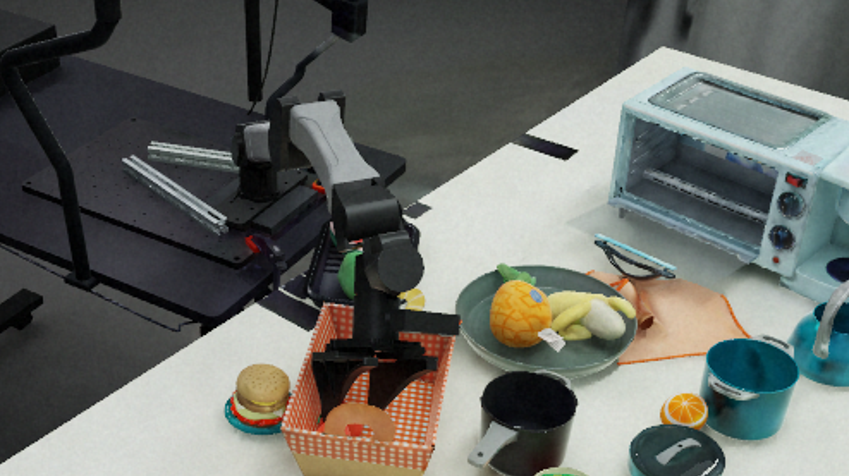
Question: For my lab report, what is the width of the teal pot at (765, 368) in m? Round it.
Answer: 0.1 m or so.

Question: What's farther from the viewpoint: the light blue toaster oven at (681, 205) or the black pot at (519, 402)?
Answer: The light blue toaster oven is more distant.

